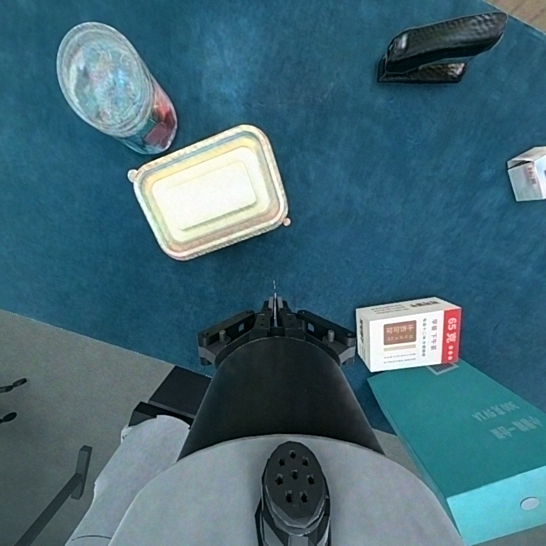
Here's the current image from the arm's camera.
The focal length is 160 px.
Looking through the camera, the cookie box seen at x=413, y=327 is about 0.268m away.
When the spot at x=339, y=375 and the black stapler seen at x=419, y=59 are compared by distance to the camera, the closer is the spot at x=339, y=375.
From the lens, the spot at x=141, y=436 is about 0.322m away.
